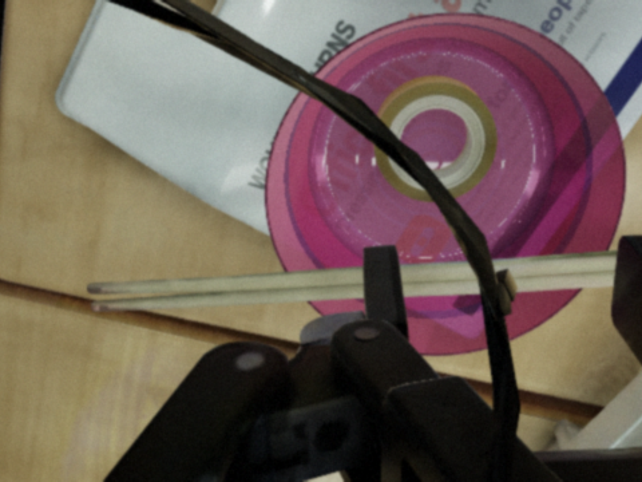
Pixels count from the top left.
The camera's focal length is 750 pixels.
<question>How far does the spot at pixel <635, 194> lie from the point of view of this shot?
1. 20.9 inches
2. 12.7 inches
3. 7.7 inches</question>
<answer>2</answer>
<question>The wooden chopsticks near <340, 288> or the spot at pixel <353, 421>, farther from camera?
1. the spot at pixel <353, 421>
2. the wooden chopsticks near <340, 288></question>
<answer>2</answer>
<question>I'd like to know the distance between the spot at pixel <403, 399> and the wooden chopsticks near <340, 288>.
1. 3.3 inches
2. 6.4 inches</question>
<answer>2</answer>
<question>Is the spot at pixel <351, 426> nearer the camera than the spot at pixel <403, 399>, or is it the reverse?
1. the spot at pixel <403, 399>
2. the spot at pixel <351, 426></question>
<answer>1</answer>
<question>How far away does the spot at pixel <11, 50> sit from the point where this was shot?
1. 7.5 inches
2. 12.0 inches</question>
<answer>2</answer>
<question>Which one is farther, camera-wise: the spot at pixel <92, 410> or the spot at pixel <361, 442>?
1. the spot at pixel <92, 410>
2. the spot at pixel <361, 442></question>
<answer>1</answer>
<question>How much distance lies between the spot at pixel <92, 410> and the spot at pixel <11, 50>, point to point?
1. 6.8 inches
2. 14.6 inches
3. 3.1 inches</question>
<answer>1</answer>
